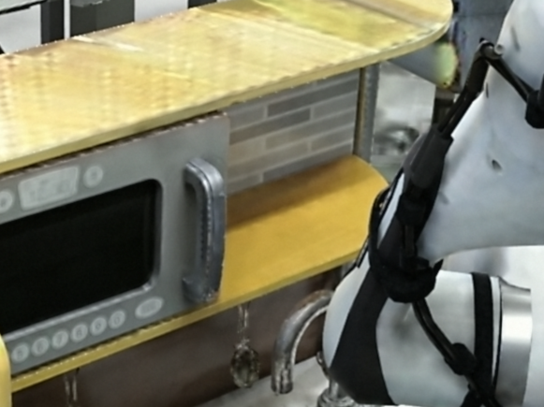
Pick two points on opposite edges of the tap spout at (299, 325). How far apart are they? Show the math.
True size ≈ 9.2 cm
Edge pixels: (272, 390), (315, 291)
Size in pixels = √((315 − 272)² + (390 − 291)²) = 108 px
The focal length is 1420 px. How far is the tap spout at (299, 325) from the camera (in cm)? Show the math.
Distance = focal length × true size / size in pixels = 1420 × 9.2 / 108 = 121.0 cm
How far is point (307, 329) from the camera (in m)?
1.434
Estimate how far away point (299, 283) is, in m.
1.398
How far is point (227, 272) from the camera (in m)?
1.138
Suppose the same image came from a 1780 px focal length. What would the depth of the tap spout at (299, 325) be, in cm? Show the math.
Distance = focal length × true size / size in pixels = 1780 × 9.2 / 108 = 151.6 cm
